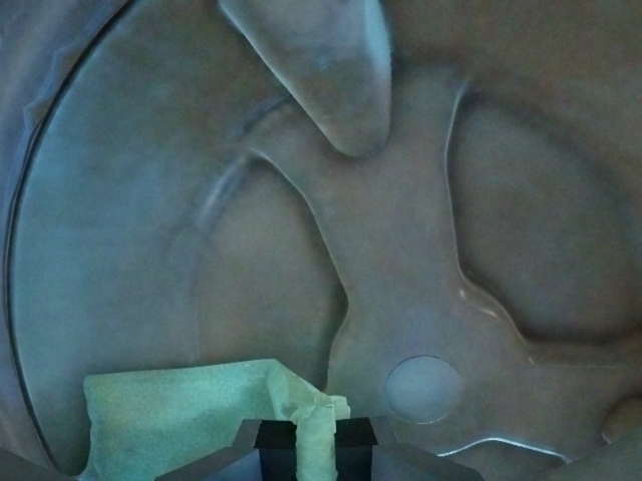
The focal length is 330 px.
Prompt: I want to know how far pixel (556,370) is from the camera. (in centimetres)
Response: 9.4 centimetres

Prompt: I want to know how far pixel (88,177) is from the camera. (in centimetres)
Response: 7.3 centimetres

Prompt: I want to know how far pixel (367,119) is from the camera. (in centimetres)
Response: 8.0 centimetres

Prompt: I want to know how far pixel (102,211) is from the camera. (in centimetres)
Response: 8.5 centimetres

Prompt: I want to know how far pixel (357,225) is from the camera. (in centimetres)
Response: 10.9 centimetres

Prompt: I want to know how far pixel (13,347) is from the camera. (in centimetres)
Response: 6.4 centimetres

